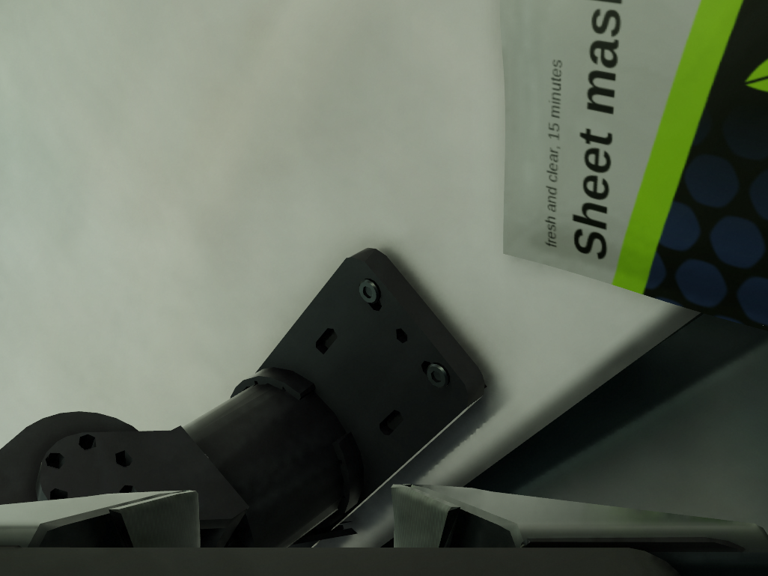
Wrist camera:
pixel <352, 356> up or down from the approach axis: down
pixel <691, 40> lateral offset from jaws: 10 cm to the right
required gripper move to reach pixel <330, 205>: 0 cm to the right, then 1 cm up, then 27 cm forward
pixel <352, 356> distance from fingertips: 26 cm
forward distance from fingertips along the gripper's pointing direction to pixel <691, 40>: 15 cm
